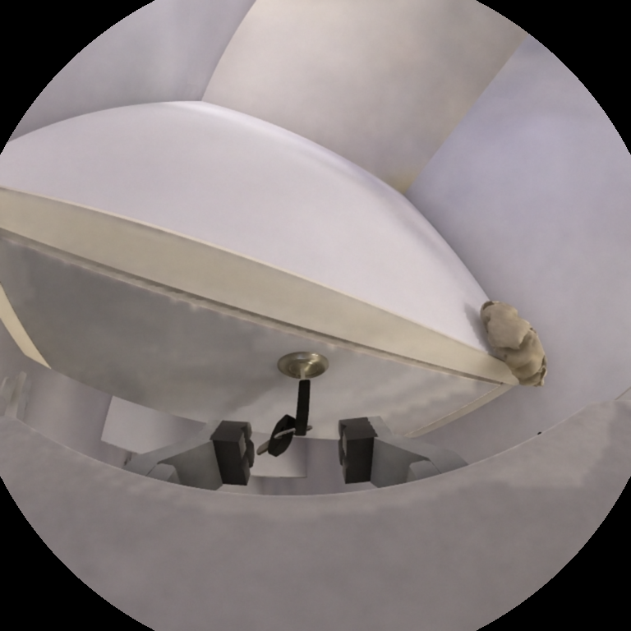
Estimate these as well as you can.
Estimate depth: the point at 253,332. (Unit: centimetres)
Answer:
Roughly 10.1 cm
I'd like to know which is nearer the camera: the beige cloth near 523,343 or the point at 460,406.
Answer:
The beige cloth near 523,343
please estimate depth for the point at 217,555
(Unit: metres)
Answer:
Roughly 0.017 m
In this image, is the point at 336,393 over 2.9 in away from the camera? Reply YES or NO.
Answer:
YES
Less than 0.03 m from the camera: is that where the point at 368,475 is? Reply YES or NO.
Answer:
NO
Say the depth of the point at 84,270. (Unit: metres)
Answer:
Roughly 0.067 m
